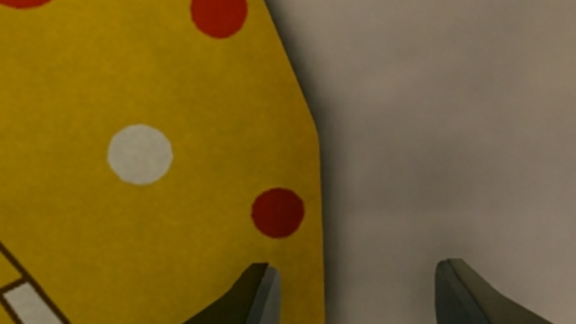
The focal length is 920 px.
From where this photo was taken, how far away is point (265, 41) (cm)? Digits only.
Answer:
19.7
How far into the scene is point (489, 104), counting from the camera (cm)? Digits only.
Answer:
21.8
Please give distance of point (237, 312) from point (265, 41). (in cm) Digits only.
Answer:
6.2
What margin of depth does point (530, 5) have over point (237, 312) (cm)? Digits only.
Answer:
4.8
